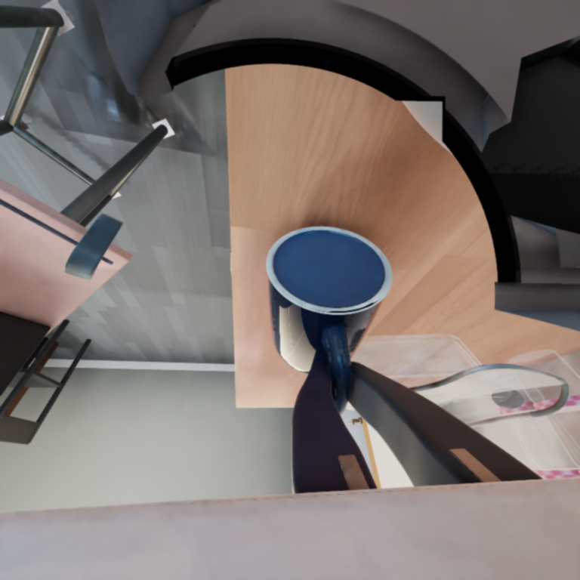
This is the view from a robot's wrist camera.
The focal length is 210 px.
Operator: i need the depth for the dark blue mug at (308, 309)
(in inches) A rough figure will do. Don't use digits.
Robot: Five inches.
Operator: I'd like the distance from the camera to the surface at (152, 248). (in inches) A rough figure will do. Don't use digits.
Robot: Fifty-two inches.
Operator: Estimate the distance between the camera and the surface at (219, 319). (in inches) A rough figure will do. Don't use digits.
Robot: Seventy-seven inches.
